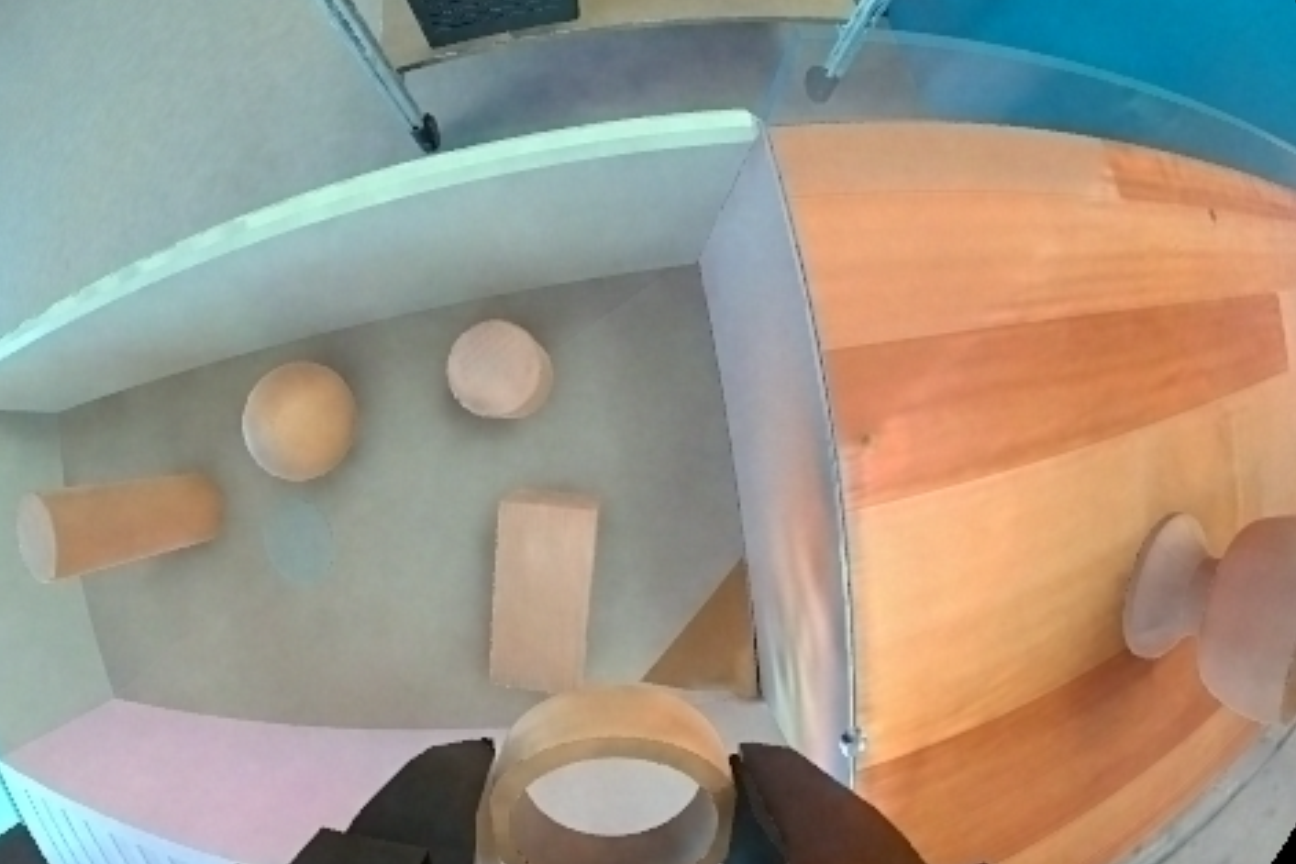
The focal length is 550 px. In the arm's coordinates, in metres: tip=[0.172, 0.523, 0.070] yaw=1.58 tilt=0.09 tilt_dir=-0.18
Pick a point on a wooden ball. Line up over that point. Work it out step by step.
Wooden ball: pixel (279, 433)
Going straight down, the gripper lands at: (615, 613)
Offset right in the image ≈ -0.104 m
Offset up in the image ≈ 0.063 m
Image right, in the arm's axes = (cos(yaw), sin(yaw)) = (cos(1.58), sin(1.58)) = (-0.009, 1.000)
Image up, in the arm's axes = (-sin(yaw), cos(yaw)) = (-1.000, -0.009)
Move = offset right × image right + offset up × image up = -0.104 × (-0.009, 1.000) + 0.063 × (-1.000, -0.009) = (-0.062, -0.105) m
Goal = tip + move = (0.172, 0.523) + (-0.062, -0.105) = (0.110, 0.418) m
Length of the move = √((-0.062)² + (-0.105)²) = 0.122 m
Lined up before the move (within 0.02 m)? 0.122 ≥ 0.02, so no
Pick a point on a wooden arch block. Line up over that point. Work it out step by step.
Wooden arch block: pixel (543, 562)
Going straight down, the gripper lands at: (615, 613)
Offset right in the image ≈ -0.022 m
Offset up in the image ≈ 0.026 m
Image right, in the arm's axes = (cos(yaw), sin(yaw)) = (cos(1.58), sin(1.58)) = (-0.009, 1.000)
Image up, in the arm's axes = (-sin(yaw), cos(yaw)) = (-1.000, -0.009)
Move = offset right × image right + offset up × image up = -0.022 × (-0.009, 1.000) + 0.026 × (-1.000, -0.009) = (-0.026, -0.022) m
Goal = tip + move = (0.172, 0.523) + (-0.026, -0.022) = (0.146, 0.501) m
Length of the move = √((-0.026)² + (-0.022)²) = 0.034 m
Lined up before the move (within 0.02 m)? 0.034 ≥ 0.02, so no
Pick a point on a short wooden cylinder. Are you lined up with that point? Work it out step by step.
Short wooden cylinder: pixel (499, 383)
Going straight down, the gripper lands at: (615, 613)
Offset right in the image ≈ -0.034 m
Offset up in the image ≈ 0.078 m
Image right, in the arm's axes = (cos(yaw), sin(yaw)) = (cos(1.58), sin(1.58)) = (-0.009, 1.000)
Image up, in the arm's axes = (-sin(yaw), cos(yaw)) = (-1.000, -0.009)
Move = offset right × image right + offset up × image up = -0.034 × (-0.009, 1.000) + 0.078 × (-1.000, -0.009) = (-0.078, -0.035) m
Goal = tip + move = (0.172, 0.523) + (-0.078, -0.035) = (0.094, 0.488) m
Length of the move = √((-0.078)² + (-0.035)²) = 0.085 m
Lined up (within 0.02 m)? 0.085 ≥ 0.02, so no
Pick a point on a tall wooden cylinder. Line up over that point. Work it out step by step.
Tall wooden cylinder: pixel (125, 518)
Going straight down, the gripper lands at: (615, 613)
Offset right in the image ≈ -0.164 m
Offset up in the image ≈ 0.034 m
Image right, in the arm's axes = (cos(yaw), sin(yaw)) = (cos(1.58), sin(1.58)) = (-0.009, 1.000)
Image up, in the arm's axes = (-sin(yaw), cos(yaw)) = (-1.000, -0.009)
Move = offset right × image right + offset up × image up = -0.164 × (-0.009, 1.000) + 0.034 × (-1.000, -0.009) = (-0.033, -0.164) m
Goal = tip + move = (0.172, 0.523) + (-0.033, -0.164) = (0.139, 0.359) m
Length of the move = √((-0.033)² + (-0.164)²) = 0.167 m
Lined up before the move (within 0.02 m)? 0.167 ≥ 0.02, so no
